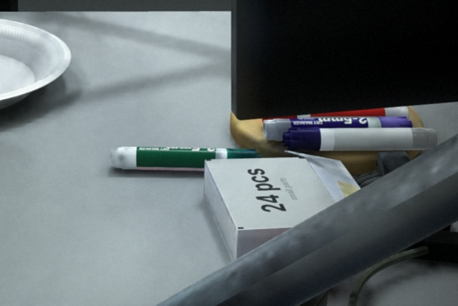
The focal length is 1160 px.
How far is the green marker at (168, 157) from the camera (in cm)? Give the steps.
Real span ≈ 1.8 cm
Edge pixels: (168, 169), (169, 147)
Span in pixels = √((169 - 168)² + (169 - 147)²) = 22 px
Depth = focal length · real span / span in pixels = 1160 · 1.8 / 22 = 94.9 cm
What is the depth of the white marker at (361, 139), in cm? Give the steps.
Real span ≈ 9.6 cm
Edge pixels: (321, 139), (437, 139)
Span in pixels = 437 - 321 = 116 px
Depth = focal length · real span / span in pixels = 1160 · 9.6 / 116 = 96.0 cm
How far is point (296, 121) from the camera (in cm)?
96.1
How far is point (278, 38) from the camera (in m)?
0.639
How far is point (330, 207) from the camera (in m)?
0.530
